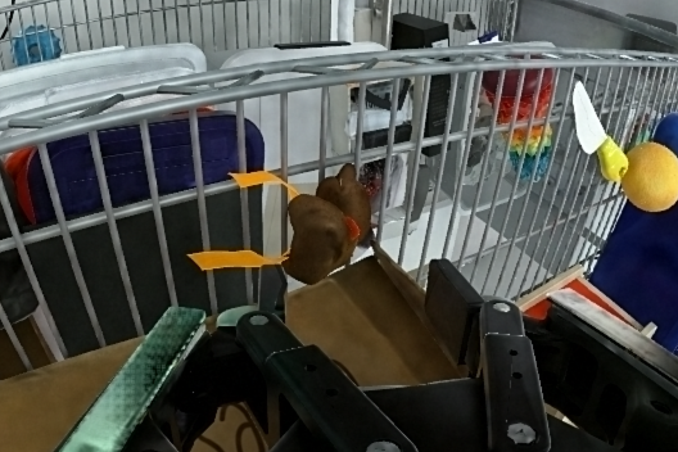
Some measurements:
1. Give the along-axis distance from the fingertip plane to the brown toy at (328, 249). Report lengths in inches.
~1.2 in.
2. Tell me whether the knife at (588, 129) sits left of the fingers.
No.
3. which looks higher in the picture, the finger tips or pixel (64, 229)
Pixel (64, 229).
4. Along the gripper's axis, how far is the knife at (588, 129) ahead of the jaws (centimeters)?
~15.6 cm.
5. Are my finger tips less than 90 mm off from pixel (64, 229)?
No.
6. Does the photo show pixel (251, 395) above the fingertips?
No.
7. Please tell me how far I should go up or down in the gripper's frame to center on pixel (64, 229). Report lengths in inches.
0.6 in up.
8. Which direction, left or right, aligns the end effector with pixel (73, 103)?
Left.
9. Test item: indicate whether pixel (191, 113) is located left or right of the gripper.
Left.
